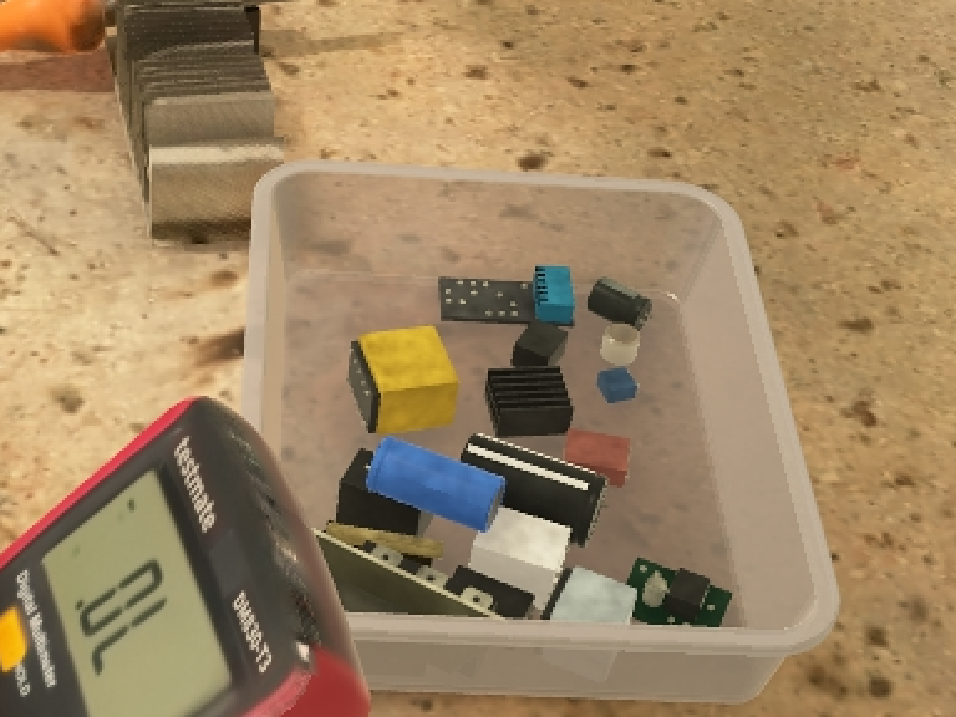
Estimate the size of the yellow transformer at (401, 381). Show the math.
Real span ~ 3.3 cm
Edges: (395, 330), (408, 430)
Apparent span = sqrt((408 - 395)**2 + (430 - 330)**2) = 101 px
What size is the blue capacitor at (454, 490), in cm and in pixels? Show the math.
Real span ~ 4.0 cm
Edges: (371, 460), (500, 507)
Apparent span = sqrt((500 - 371)**2 + (507 - 460)**2) = 137 px
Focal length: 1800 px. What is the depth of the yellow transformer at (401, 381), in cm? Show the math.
Depth = focal length * real span / apparent span = 1800 * 3.3 / 101 = 58.8 cm
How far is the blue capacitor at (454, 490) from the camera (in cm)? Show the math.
Depth = focal length * real span / apparent span = 1800 * 4.0 / 137 = 52.6 cm
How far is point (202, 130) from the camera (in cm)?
62.6
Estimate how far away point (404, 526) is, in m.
0.53
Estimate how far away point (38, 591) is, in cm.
40.4
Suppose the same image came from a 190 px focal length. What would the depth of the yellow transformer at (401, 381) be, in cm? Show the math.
Depth = focal length * real span / apparent span = 190 * 3.3 / 101 = 6.2 cm
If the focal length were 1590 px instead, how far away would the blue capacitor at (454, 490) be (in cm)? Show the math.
Depth = focal length * real span / apparent span = 1590 * 4.0 / 137 = 46.4 cm
